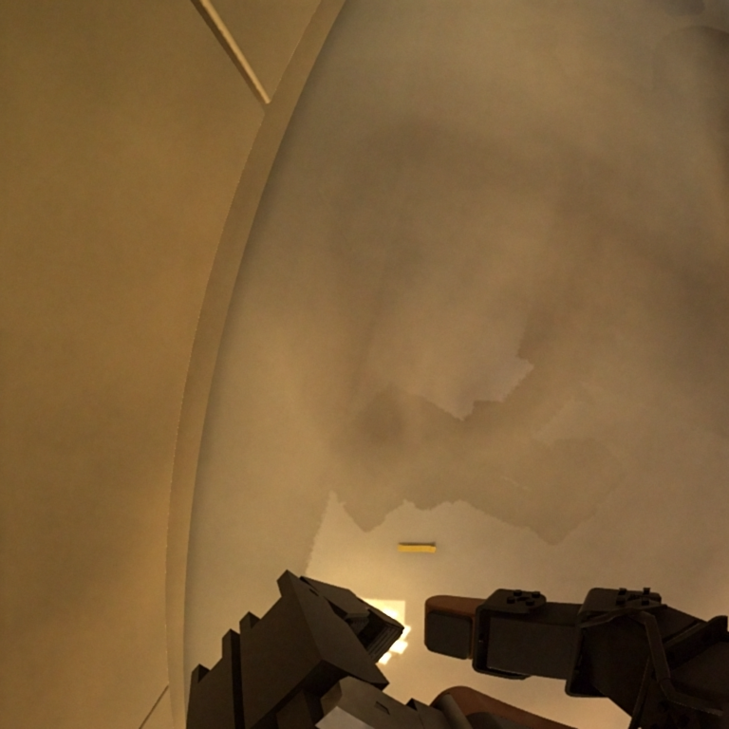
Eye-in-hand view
The depth of the spot at pixel (591, 671) is 9.1 cm.
The spot at pixel (260, 624) sits 8.5 cm from the camera.
The spot at pixel (193, 716) appears at a camera distance of 6.4 cm.
As the crow flies, the spot at pixel (525, 668) to the spot at pixel (313, 627) is 10.4 cm.
The spot at pixel (509, 644) has a depth from the camera of 11.4 cm.
